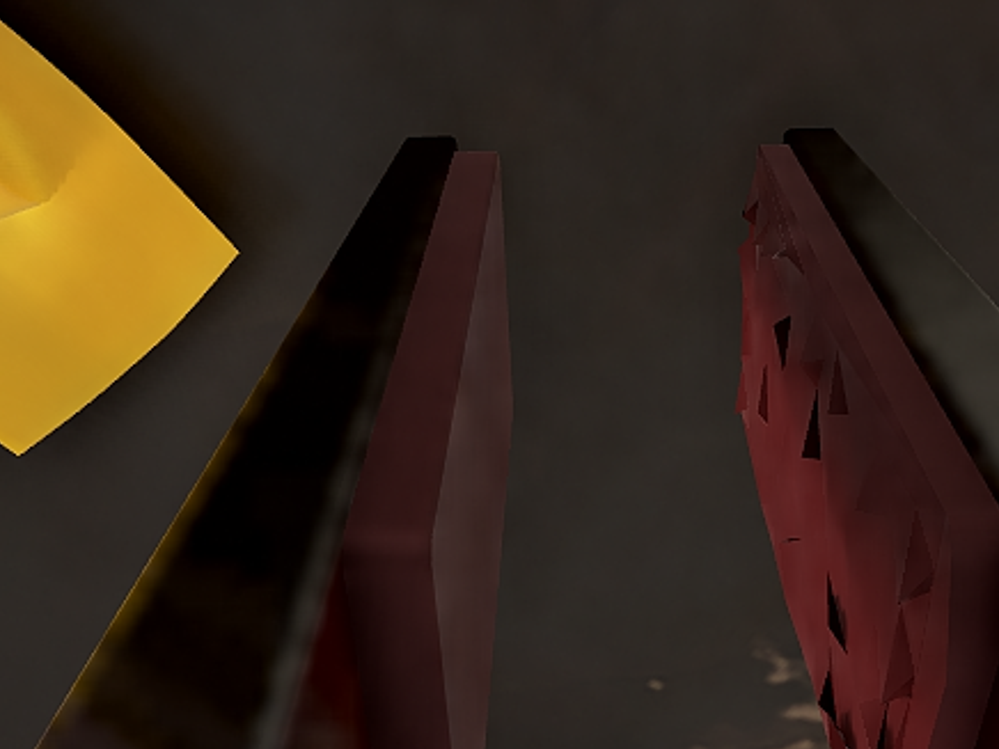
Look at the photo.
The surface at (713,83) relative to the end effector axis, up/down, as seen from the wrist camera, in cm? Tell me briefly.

Jog 0.5cm up.

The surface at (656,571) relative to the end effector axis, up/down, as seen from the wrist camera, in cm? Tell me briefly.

Jog 6.0cm down.

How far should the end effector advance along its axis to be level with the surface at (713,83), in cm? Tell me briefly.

Close to 3.9cm.

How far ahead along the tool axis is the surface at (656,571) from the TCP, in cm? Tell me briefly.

3.9cm forward.

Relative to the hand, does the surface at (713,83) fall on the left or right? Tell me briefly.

My answer: right.

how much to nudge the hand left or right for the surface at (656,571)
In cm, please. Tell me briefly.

Something like 0.8cm to the right.

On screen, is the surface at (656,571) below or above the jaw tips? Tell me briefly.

The surface at (656,571) appears below the jaw tips in the photo.

